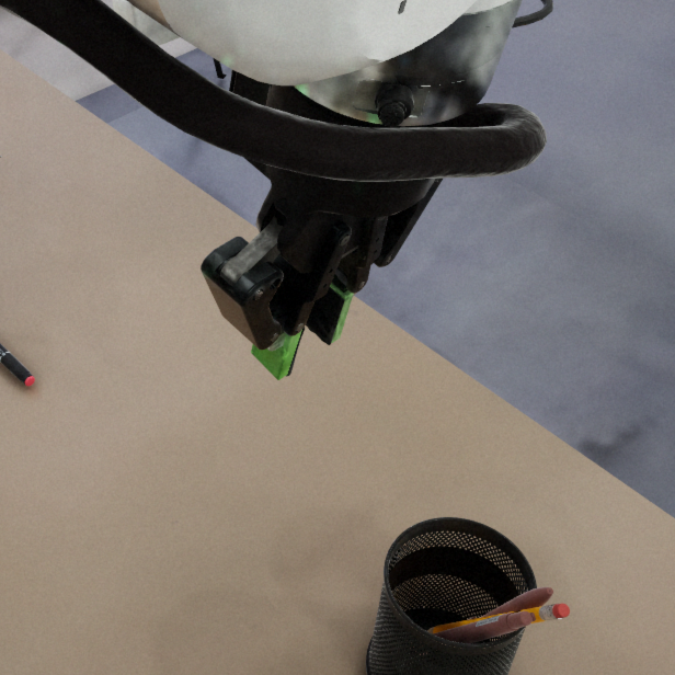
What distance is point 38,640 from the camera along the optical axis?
66.8 cm

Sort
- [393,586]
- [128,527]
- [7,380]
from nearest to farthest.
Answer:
[393,586], [128,527], [7,380]

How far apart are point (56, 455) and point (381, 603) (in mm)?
275

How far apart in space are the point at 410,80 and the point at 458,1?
0.072m

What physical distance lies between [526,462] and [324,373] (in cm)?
16.3

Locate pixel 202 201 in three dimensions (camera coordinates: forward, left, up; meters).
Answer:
(0.996, 0.124, 0.125)

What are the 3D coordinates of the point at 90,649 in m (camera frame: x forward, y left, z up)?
(0.667, 0.152, -0.192)

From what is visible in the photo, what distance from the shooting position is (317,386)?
84.2cm

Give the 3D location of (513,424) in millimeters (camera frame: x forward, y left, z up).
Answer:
(832, -128, -64)

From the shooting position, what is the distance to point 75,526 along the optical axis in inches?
28.74

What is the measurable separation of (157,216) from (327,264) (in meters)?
0.527

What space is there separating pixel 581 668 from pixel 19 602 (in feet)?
1.148

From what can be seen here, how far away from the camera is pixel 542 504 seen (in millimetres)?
781

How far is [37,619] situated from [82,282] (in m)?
0.320

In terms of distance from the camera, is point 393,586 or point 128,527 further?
point 128,527

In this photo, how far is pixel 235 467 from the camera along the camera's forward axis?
30.67 inches

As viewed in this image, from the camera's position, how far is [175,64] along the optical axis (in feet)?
1.115

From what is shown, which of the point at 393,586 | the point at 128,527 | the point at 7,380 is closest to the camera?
the point at 393,586

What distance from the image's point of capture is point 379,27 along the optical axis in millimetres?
287

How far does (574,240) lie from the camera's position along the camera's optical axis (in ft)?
8.004

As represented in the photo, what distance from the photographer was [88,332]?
2.830ft
